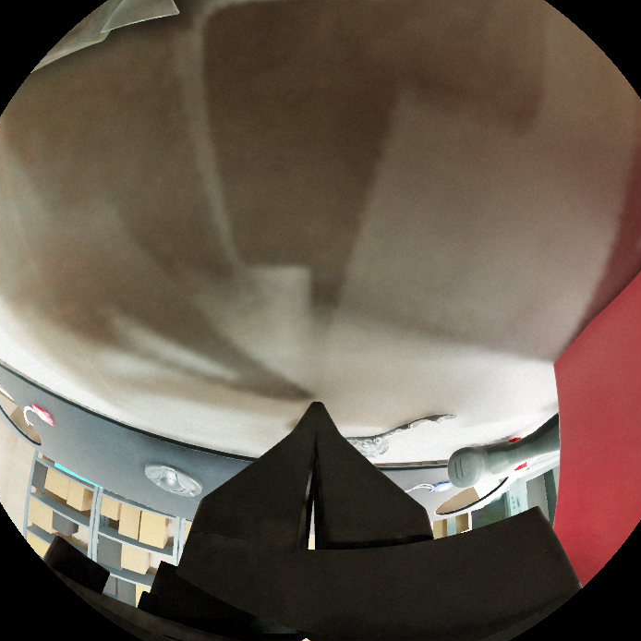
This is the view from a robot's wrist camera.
[request] When you look at this picture and think about how far things are from the camera, which would you say is nearer, point 404,469 or point 256,544? Use a full sentence.
[reply] Of point 404,469 and point 256,544, nearest the camera position is point 256,544.
[request] Of point 554,428 and point 207,466, which has the smaller depth? Use a full sentence.
[reply] Of point 554,428 and point 207,466, the lower depth value goes to point 554,428.
[request] Give me the range from the camera to the long black board @ 93,450. Use a full sentence.
[reply] Measured from the camera, the long black board @ 93,450 is 257 mm away.
[request] Camera-to-point 445,522 range? Use a full sentence.
[reply] Seen from the camera, point 445,522 lies at a depth of 933 mm.
[request] camera to point 241,539 distance pls
Use a full sentence.
[reply] The range from the camera to point 241,539 is 31 mm.
[request] depth of point 599,328
Use a full sentence.
[reply] Point 599,328 appears at a camera distance of 59 mm.
